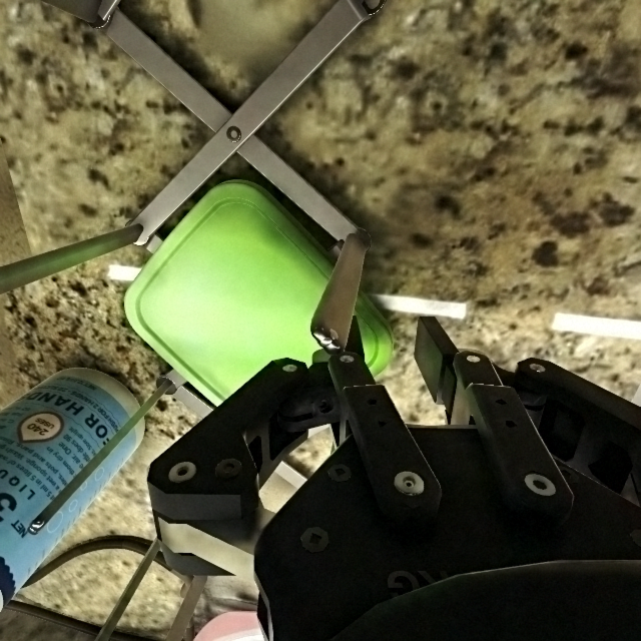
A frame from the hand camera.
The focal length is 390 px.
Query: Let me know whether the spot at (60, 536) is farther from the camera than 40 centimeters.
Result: no
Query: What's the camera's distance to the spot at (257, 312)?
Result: The z-distance from the camera to the spot at (257, 312) is 18.1 centimeters.
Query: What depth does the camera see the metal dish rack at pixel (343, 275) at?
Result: The picture puts the metal dish rack at pixel (343, 275) at a depth of 11.5 centimeters.
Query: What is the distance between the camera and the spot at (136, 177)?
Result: Looking through the camera, the spot at (136, 177) is about 17.9 centimeters away.
